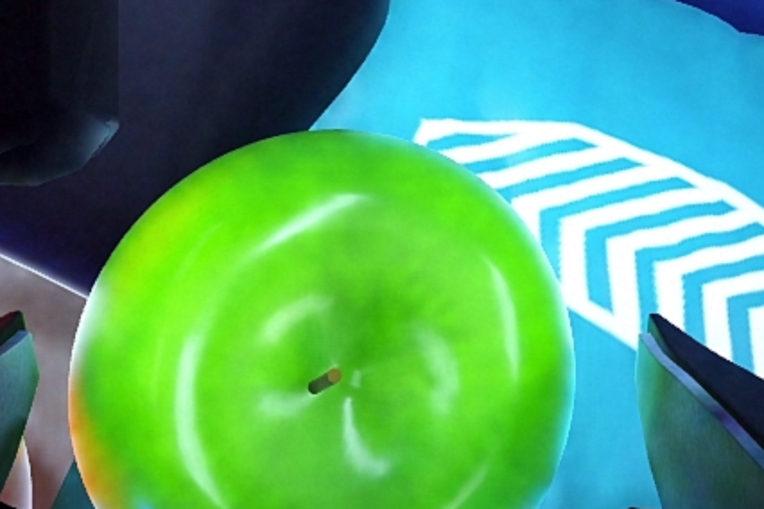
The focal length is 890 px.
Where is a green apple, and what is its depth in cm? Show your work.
Pixel: (390, 343)
Endpoints: (80, 319), (573, 401)
Size in pixels = sqrt((573 - 80)^2 + (401 - 319)^2) = 500 px
Actual size: about 7.2 cm
Distance from the camera = focal length * actual size / size in pixels = 890 * 7.2 / 500 = 12.8 cm
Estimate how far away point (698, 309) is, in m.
0.19
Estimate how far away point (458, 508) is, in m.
0.12
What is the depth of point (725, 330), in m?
0.19
